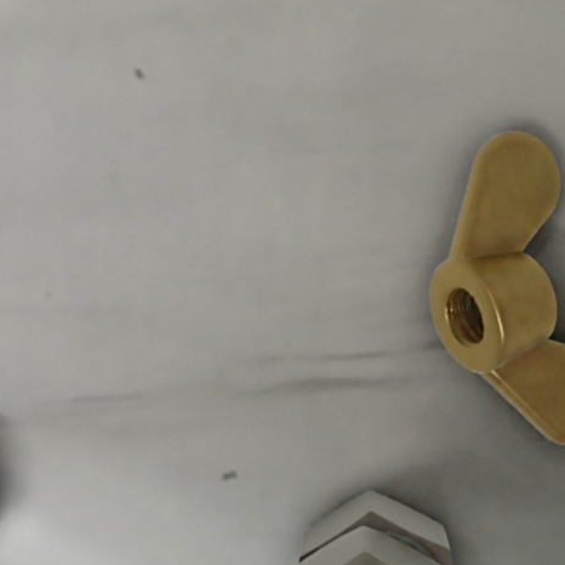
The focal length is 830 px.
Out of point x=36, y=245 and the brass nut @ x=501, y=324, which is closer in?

The brass nut @ x=501, y=324 is nearer the lens.

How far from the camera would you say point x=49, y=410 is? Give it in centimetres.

Roughly 14.3cm from the viewpoint.

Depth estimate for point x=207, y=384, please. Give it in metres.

Somewhere near 0.140m.

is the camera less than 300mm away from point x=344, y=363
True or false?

True

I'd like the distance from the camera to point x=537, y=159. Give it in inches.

I'd say 5.0in.

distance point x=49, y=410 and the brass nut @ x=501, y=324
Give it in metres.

Somewhere around 0.077m.

